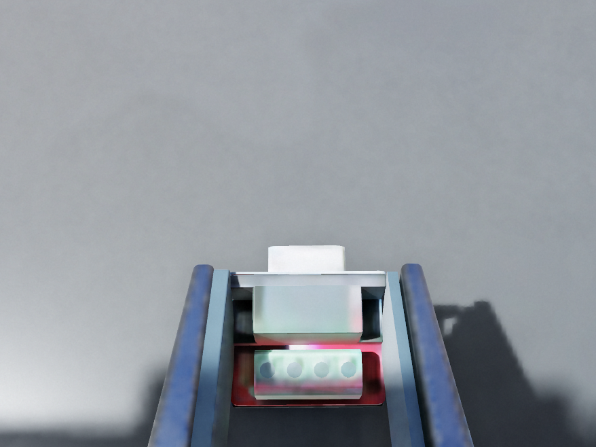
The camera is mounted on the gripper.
the depth at point (179, 126)?
21.0 cm
I'd like to know the distance between point (473, 217) and the electronic component at (292, 352).
8.5 cm
is point (451, 226) behind the electronic component at (292, 352) depth-wise
Yes
What's the front-to-back distance from point (244, 373) to point (473, 217), relative to the camera?
5.5 cm
